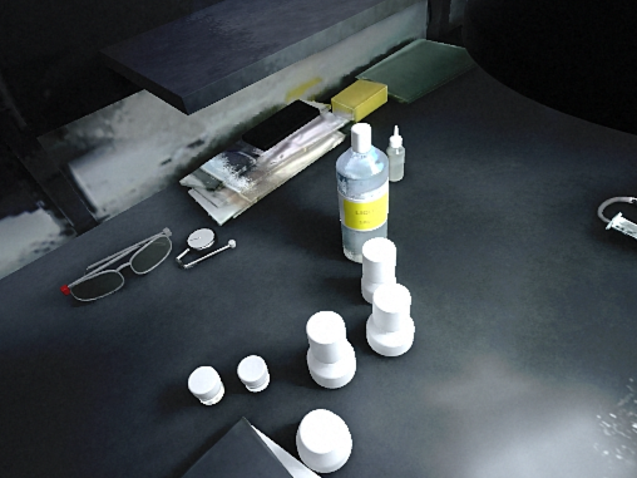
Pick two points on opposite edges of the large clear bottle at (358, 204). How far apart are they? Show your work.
Real span ≈ 4.5 cm
Edges: (338, 204), (387, 204)
Apparent span = 387 − 338 = 49 px
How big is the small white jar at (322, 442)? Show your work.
Real span ≈ 4.2 cm
Edges: (310, 467), (336, 415)
Apparent span = √((336 − 310)² + (467 − 415)²) = 58 px
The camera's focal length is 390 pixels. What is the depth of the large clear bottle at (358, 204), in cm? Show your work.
Depth = focal length × real span / apparent span = 390 × 4.5 / 49 = 35.8 cm
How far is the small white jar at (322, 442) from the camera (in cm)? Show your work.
Depth = focal length × real span / apparent span = 390 × 4.2 / 58 = 28.2 cm
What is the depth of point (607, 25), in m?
0.127
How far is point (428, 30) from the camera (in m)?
0.868
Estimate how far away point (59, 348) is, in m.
0.398
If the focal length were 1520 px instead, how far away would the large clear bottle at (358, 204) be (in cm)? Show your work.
Depth = focal length × real span / apparent span = 1520 × 4.5 / 49 = 139.6 cm
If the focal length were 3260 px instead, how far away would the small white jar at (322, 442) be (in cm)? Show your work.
Depth = focal length × real span / apparent span = 3260 × 4.2 / 58 = 236.1 cm
